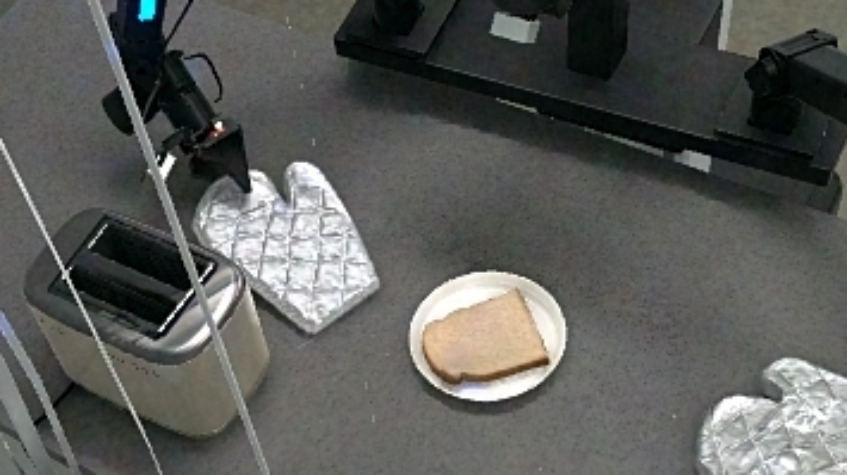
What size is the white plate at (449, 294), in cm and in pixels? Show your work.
Physical span ≈ 18.9 cm
Edge pixels: (407, 336), (564, 336)
Span in the image = 564 − 407 = 157 px
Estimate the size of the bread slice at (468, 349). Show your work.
Physical span ≈ 14.0 cm
Edge pixels: (428, 365), (535, 324)
Span in the image = √((535 − 428)² + (365 − 324)²) = 115 px
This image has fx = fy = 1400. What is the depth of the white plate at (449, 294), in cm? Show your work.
Depth = focal length × physical span / span in the image = 1400 × 18.9 / 157 = 168.5 cm
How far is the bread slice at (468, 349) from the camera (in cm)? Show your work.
Depth = focal length × physical span / span in the image = 1400 × 14.0 / 115 = 170.4 cm
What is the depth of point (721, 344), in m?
1.662
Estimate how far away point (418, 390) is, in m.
1.694
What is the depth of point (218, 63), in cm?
202.9
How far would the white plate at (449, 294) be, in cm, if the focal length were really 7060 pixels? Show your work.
Depth = focal length × physical span / span in the image = 7060 × 18.9 / 157 = 849.9 cm
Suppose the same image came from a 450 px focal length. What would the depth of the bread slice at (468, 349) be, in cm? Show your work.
Depth = focal length × physical span / span in the image = 450 × 14.0 / 115 = 54.8 cm
